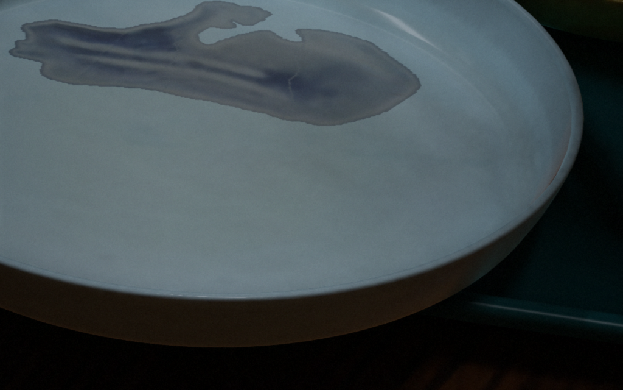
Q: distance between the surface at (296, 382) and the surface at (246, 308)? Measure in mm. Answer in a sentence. Going straight from the surface at (296, 382) to the surface at (246, 308) covers 52 mm.
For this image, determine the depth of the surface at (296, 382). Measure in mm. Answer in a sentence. The surface at (296, 382) lies at roughly 549 mm from the camera.
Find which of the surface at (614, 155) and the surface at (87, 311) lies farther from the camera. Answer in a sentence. Seen from the camera, of the surface at (614, 155) and the surface at (87, 311) the further one is the surface at (614, 155).
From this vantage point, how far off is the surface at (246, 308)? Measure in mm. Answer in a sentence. Along the camera's viewing axis, the surface at (246, 308) is 501 mm out.
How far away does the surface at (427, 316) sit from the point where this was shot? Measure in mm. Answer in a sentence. The surface at (427, 316) sits 568 mm from the camera.
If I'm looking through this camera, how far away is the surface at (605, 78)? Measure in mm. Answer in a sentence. From where the picture was taken, the surface at (605, 78) is about 634 mm away.
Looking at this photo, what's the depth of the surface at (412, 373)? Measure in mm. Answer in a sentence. The surface at (412, 373) lies at roughly 553 mm from the camera.
